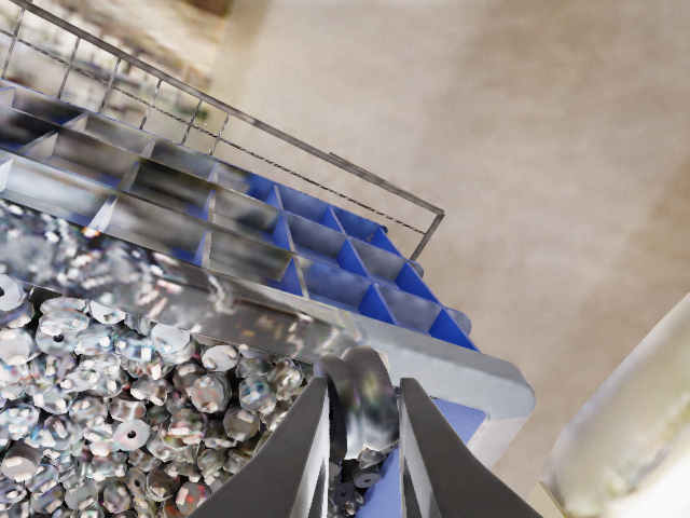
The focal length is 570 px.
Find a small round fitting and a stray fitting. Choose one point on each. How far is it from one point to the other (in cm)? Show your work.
Small round fitting: pixel (94, 404), depth: about 32.2 cm
Stray fitting: pixel (359, 392), depth: about 10.7 cm
Difference across the image: about 15.5 cm
Depth difference = 32.2 - 10.7 = 21.5 cm
Distance = sqrt(difference across the image^2 + depth difference^2) = sqrt(15.5^2 + 21.5^2) = 26.5 cm
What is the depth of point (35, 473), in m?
0.369
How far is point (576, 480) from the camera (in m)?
0.179
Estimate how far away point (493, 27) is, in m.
0.820
